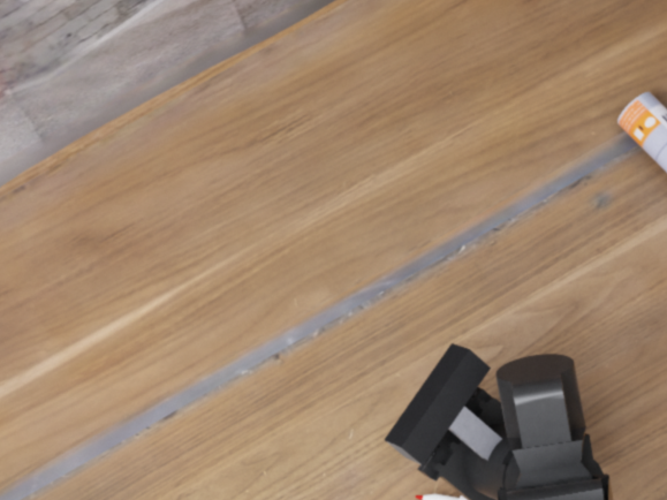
The surface at (483, 175) is how far from the camera?
[A] 294 centimetres
[B] 159 centimetres
[B]
In three-dimensional space, how far apart are the surface at (483, 175) and the surface at (464, 381)?
[A] 33 centimetres
[B] 47 centimetres
[A]
Looking at this photo, what's the depth of the surface at (651, 387)?
[A] 236 centimetres
[B] 95 centimetres
[C] 373 centimetres
[D] 150 centimetres
[D]
is the surface at (219, 363) further away than 60 centimetres from cam
[A] Yes
[B] No
[A]
Do you think the surface at (604, 93) or the surface at (464, 381) is closer to the camera?
[A] the surface at (604, 93)
[B] the surface at (464, 381)
[B]
The surface at (528, 444) and the surface at (381, 310): which is further from the camera?
[A] the surface at (528, 444)
[B] the surface at (381, 310)
[B]
Determine the distance from the surface at (219, 363) to the surface at (528, 444).
[A] 80 centimetres
[B] 41 centimetres
[B]
